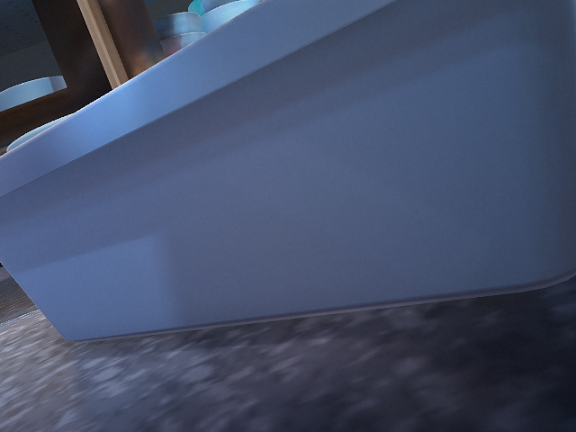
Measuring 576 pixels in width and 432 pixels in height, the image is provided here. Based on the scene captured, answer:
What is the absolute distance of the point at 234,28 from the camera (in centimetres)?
17.9

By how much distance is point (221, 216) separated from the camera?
24.2 cm

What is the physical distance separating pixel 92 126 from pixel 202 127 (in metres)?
0.050

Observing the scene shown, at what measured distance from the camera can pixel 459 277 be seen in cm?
20.1

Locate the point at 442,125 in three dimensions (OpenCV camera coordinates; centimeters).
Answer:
(5.1, -3.0, 17.7)

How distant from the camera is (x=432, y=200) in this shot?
19.1 cm

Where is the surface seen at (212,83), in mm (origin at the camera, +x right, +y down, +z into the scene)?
(-27, -48, 190)

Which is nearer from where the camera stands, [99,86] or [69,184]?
[69,184]

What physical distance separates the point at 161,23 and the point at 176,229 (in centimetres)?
54.0

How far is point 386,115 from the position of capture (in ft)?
0.603

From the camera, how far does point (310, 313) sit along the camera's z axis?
0.249 metres

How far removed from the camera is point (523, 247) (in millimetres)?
184

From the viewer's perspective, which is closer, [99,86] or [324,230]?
[324,230]

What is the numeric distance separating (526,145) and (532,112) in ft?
0.035

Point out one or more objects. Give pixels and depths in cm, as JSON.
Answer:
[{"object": "plastic container", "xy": [279, 208], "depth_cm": 22.4}]

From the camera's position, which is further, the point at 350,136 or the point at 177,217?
the point at 177,217

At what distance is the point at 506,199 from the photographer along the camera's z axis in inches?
7.04

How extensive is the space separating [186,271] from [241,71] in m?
0.123
